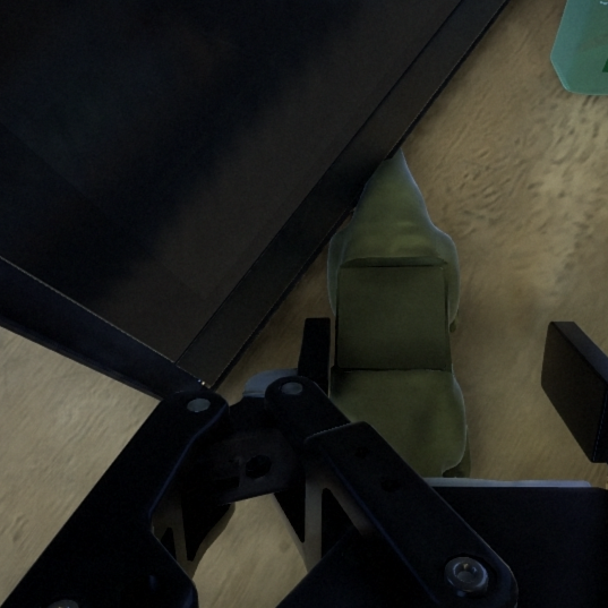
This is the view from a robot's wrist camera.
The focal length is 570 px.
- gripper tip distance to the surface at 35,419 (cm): 15.6
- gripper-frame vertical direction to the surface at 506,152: up
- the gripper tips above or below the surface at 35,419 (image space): above
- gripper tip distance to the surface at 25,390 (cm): 16.2
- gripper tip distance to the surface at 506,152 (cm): 10.5
